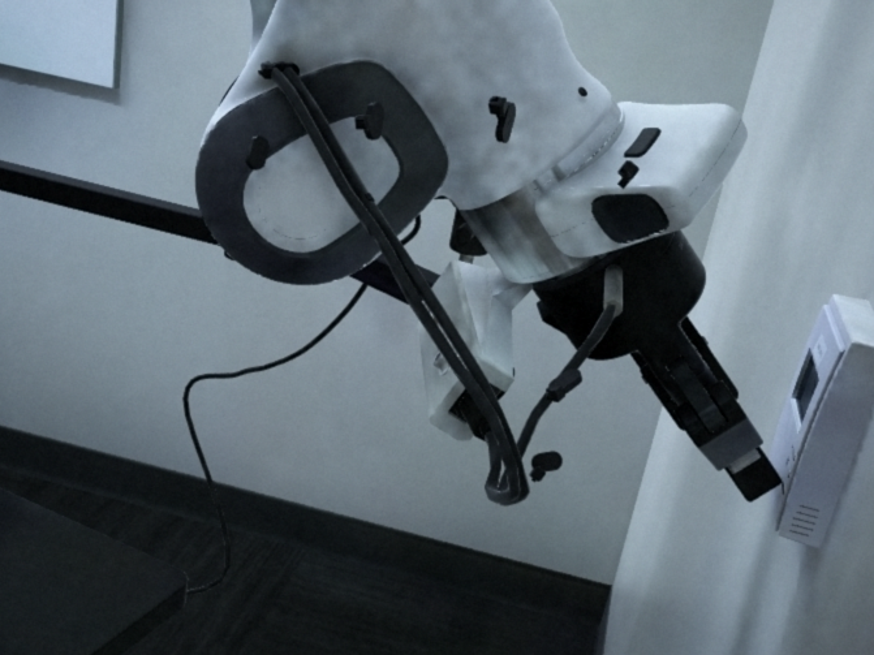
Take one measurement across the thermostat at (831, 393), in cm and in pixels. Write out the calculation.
Actual size: about 13.5 cm
Endpoints: (780, 536), (866, 300)
Size in pixels = sqrt((866 - 780)^2 + (536 - 300)^2) = 251 px
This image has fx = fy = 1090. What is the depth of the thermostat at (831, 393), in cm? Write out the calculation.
Depth = focal length * actual size / size in pixels = 1090 * 13.5 / 251 = 58.6 cm
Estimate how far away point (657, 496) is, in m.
1.642
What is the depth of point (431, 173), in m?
0.460
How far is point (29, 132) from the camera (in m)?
2.054
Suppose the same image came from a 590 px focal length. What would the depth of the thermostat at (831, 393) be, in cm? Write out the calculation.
Depth = focal length * actual size / size in pixels = 590 * 13.5 / 251 = 31.7 cm
